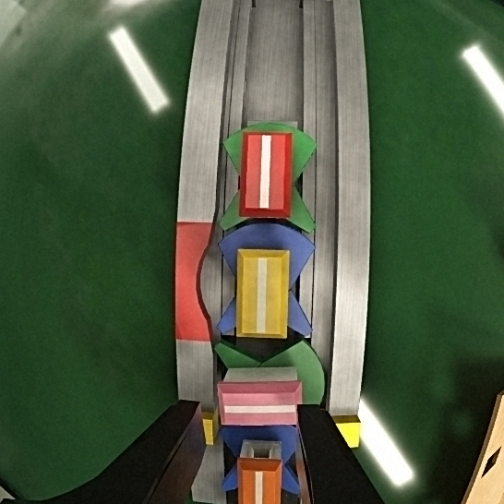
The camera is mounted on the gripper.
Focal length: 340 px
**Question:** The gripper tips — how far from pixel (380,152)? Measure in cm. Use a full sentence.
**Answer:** The straight-line distance between the gripper tips and pixel (380,152) is 13.6 cm.

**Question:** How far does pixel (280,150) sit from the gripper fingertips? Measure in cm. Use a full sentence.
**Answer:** From the fingertips, the distance to pixel (280,150) comes to 9.4 cm.

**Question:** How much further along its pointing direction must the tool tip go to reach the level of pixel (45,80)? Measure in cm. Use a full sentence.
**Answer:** Measured along the approach axis, the fingertips are short of pixel (45,80) by 8.6 cm.

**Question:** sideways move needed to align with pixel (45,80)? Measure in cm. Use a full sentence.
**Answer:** The lateral move that lines the hand up with pixel (45,80) is 14.3 cm left.

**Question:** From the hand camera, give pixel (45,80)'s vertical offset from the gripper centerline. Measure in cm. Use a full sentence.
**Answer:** According to the wrist camera, pixel (45,80) sits relative to the claw's center line at 15.2 cm up.

